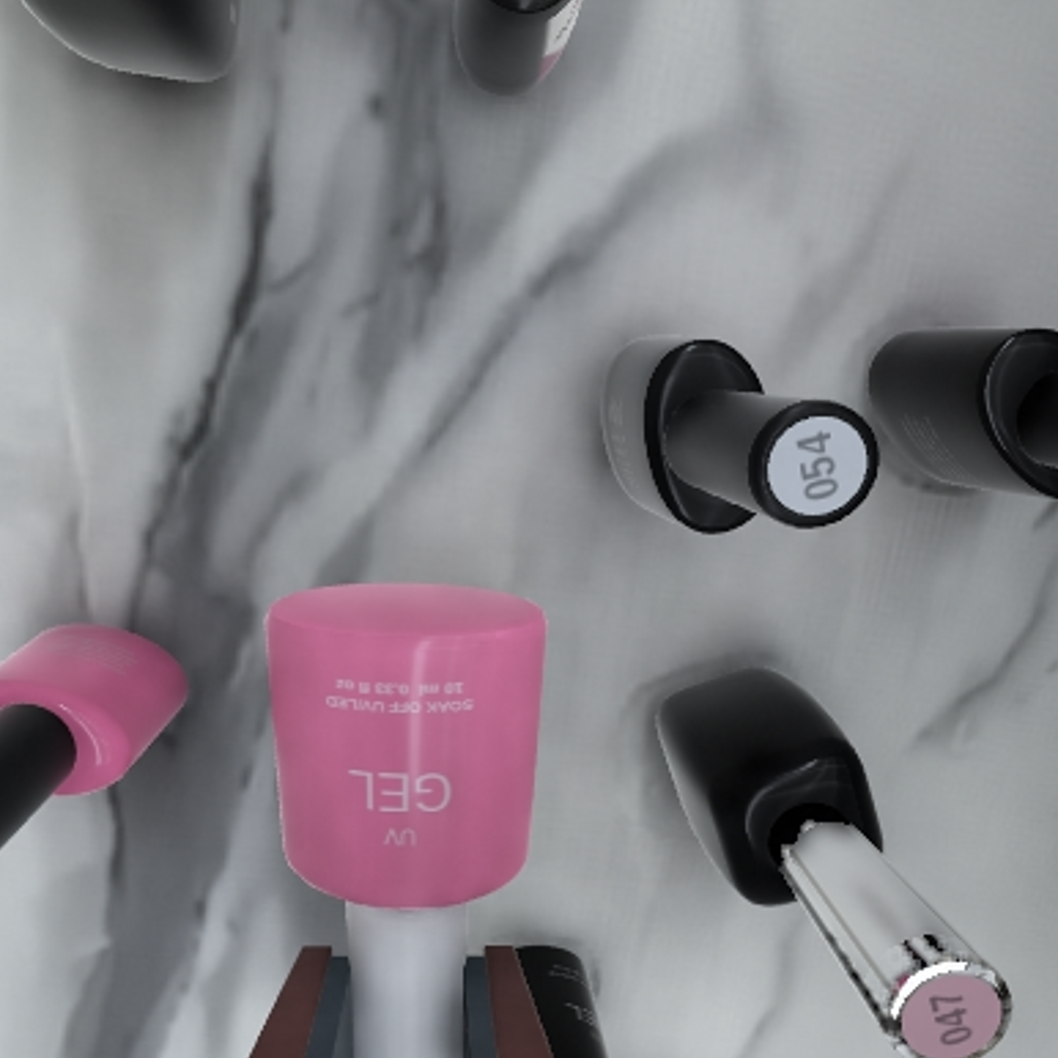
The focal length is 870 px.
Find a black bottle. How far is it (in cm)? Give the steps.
Pixel: (949, 428)
Endpoints: (994, 326), (994, 490)
Apparent size = 490 - 326 = 164 px
Actual size: about 2.9 cm
Distance from the camera = focal length * actual size / apparent size = 870 * 2.9 / 164 = 15.4 cm
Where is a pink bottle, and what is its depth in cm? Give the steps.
Pixel: (398, 829)
Endpoints: (407, 584), (407, 909)
Apparent size = 909 - 584 = 325 px
Actual size: about 4.0 cm
Distance from the camera = focal length * actual size / apparent size = 870 * 4.0 / 325 = 10.7 cm
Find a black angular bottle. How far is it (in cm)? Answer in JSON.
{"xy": [727, 727], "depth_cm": 16.2}
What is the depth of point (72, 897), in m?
0.199
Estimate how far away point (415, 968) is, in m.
0.112
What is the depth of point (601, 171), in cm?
16.3
